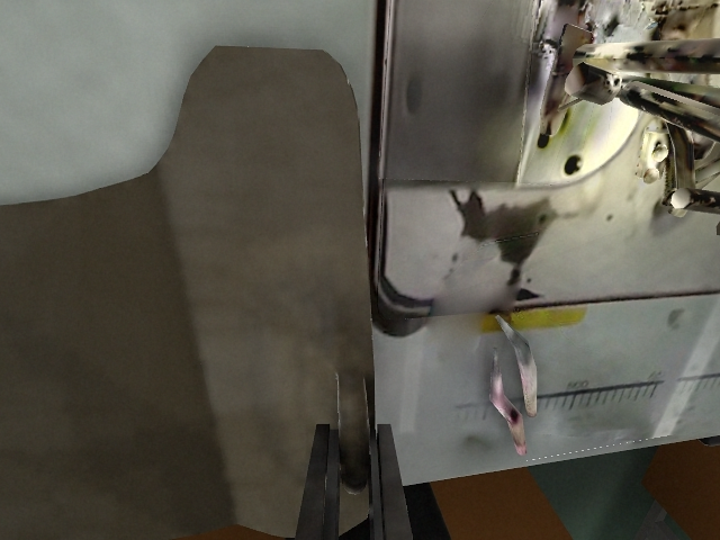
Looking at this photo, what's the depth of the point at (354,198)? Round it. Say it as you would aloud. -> eleven centimetres
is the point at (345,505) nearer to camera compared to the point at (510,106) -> no
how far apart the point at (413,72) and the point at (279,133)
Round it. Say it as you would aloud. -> five centimetres
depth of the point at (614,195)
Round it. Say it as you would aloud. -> seventeen centimetres
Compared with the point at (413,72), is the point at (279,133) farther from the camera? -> no
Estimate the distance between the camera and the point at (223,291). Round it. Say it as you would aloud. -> fourteen centimetres
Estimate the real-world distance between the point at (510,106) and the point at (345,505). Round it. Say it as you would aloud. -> seventeen centimetres
